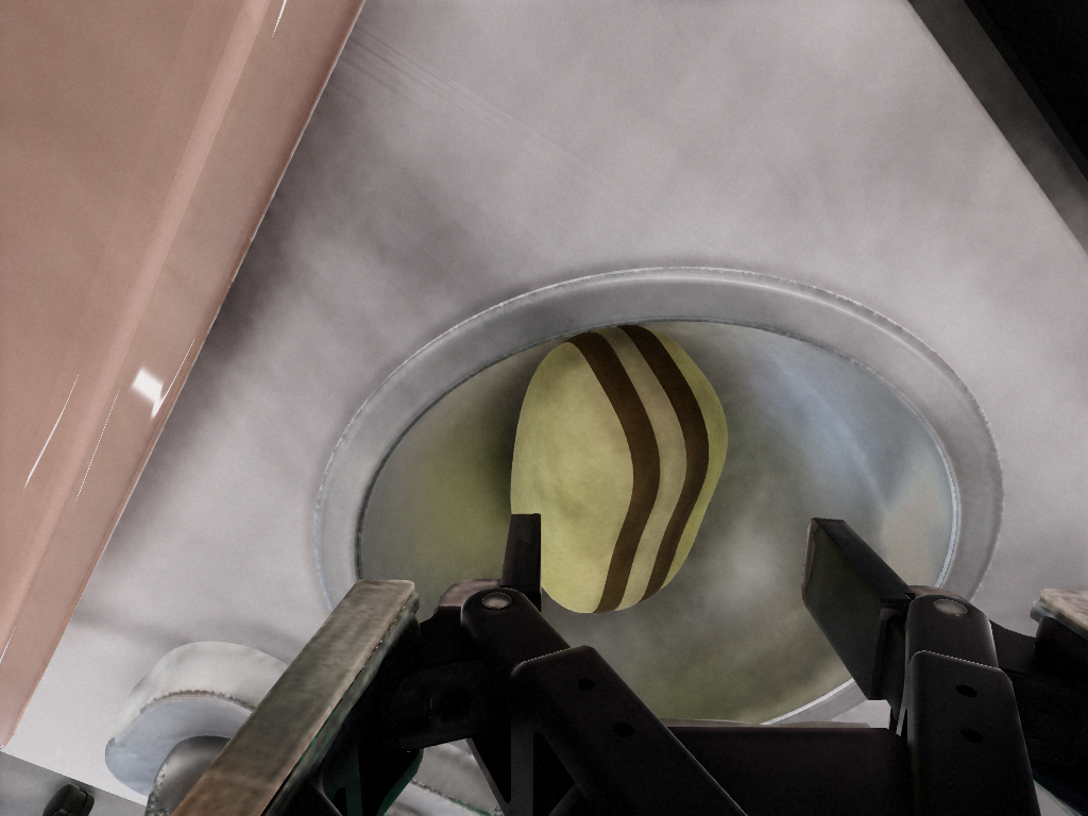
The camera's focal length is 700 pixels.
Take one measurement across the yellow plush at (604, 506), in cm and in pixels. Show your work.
Actual span ≈ 8.2 cm
Edge pixels: (578, 613), (649, 328)
Apparent span = √((649 - 578)² + (613 - 328)²) = 294 px
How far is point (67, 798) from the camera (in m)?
1.01
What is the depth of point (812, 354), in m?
0.18
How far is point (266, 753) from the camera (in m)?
0.08
